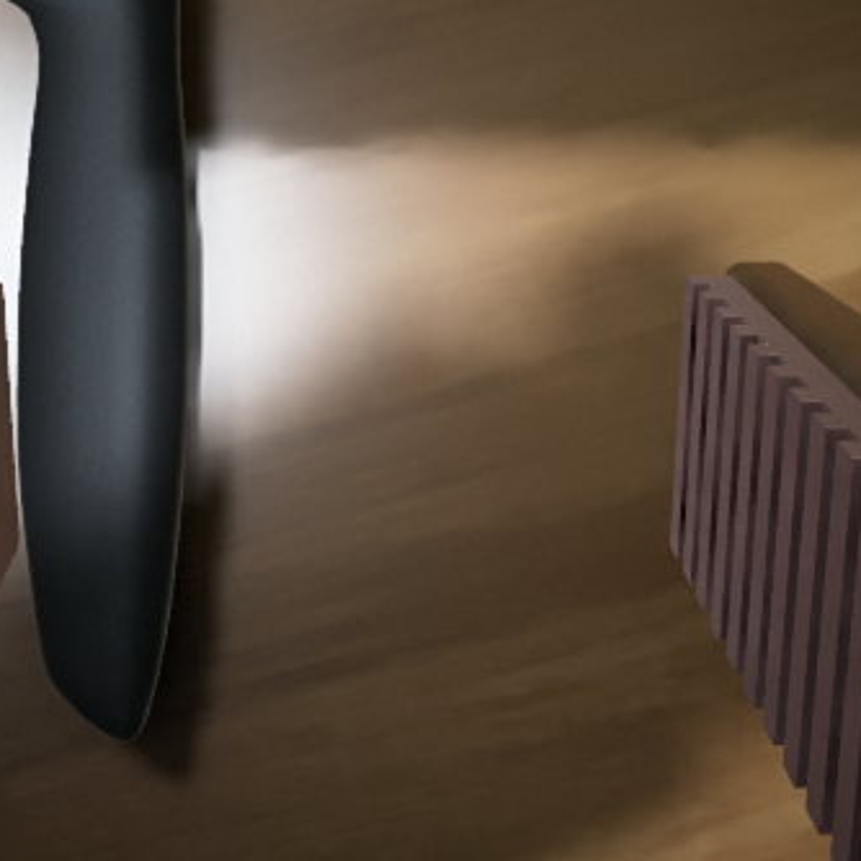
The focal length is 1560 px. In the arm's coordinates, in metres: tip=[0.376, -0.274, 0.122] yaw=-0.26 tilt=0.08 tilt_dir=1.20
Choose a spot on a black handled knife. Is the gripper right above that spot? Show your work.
Black handled knife: pixel (81, 333)
Where the gripper would land: (333, 211)
Gap right in the picture ≈ -0.034 m
Gap up in the picture ≈ -0.014 m
Picture right, in the arm's axes = (cos(yaw), sin(yaw)) = (cos(-0.26), sin(-0.26)) = (0.966, -0.257)
Picture up, in the arm's axes = (-sin(yaw), cos(yaw)) = (0.257, 0.966)
Move = gap right × picture right + gap up × picture up = -0.034 × (0.966, -0.257) + (-0.014) × (0.257, 0.966) = (-0.036, -0.005) m
Target = tip + move = (0.376, -0.274) + (-0.036, -0.005) = (0.340, -0.279) m
Length of the move = √((-0.036)² + (-0.005)²) = 0.036 m
Lined up (within 0.02 m)? 0.036 ≥ 0.02, so no
